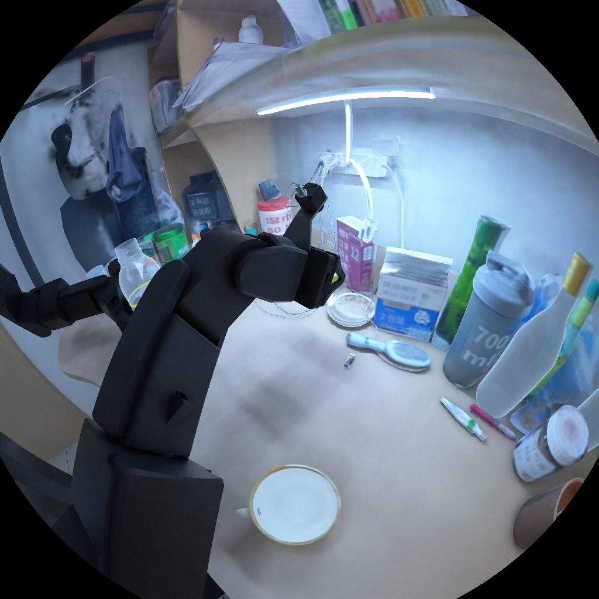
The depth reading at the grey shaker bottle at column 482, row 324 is 0.236 m.
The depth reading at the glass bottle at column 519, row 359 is 0.195 m.
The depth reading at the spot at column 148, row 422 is 0.115 m.
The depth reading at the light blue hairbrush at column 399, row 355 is 0.361 m.
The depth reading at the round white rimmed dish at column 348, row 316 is 0.463 m.
